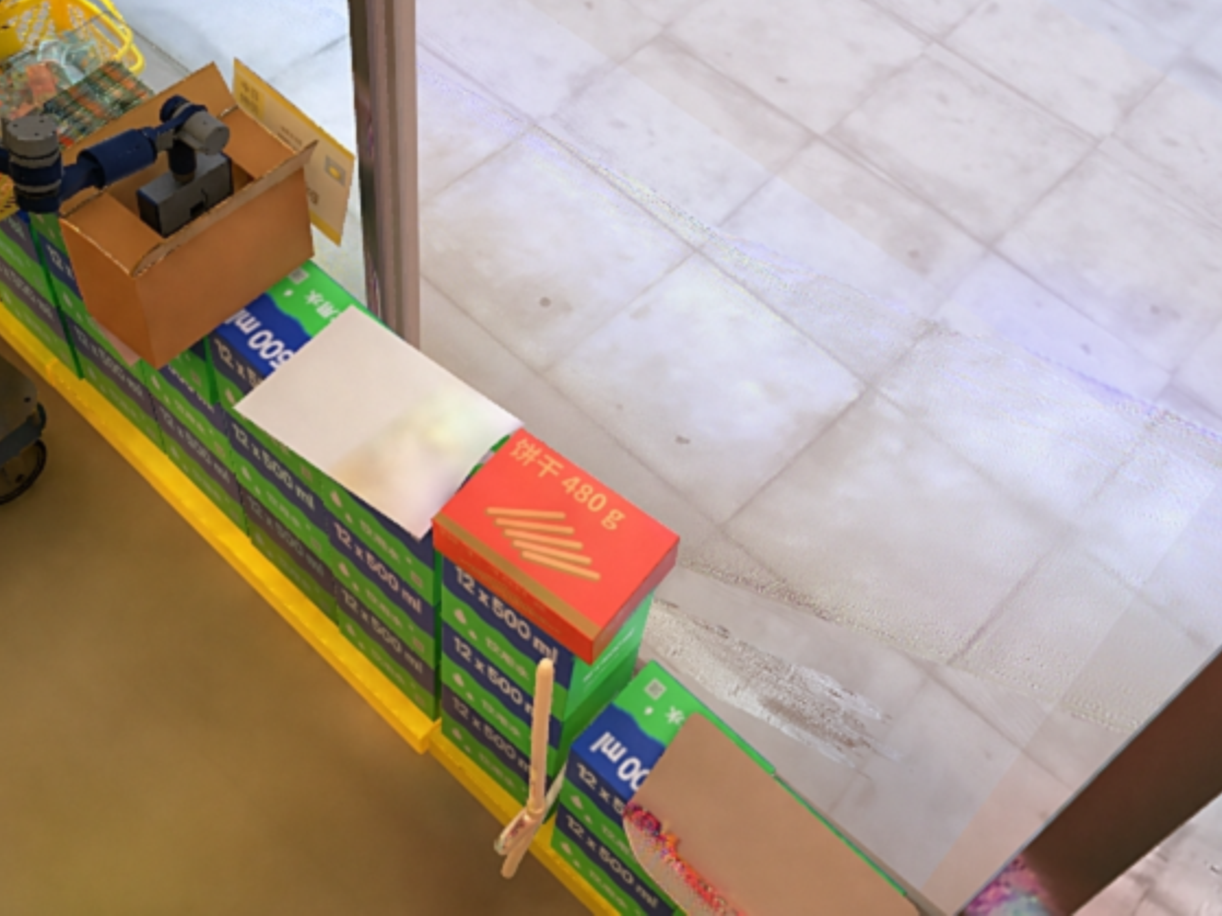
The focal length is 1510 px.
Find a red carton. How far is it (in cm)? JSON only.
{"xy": [543, 552], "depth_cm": 232.5}
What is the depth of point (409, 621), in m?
2.786
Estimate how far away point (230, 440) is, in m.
2.904
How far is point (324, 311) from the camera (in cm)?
263.3
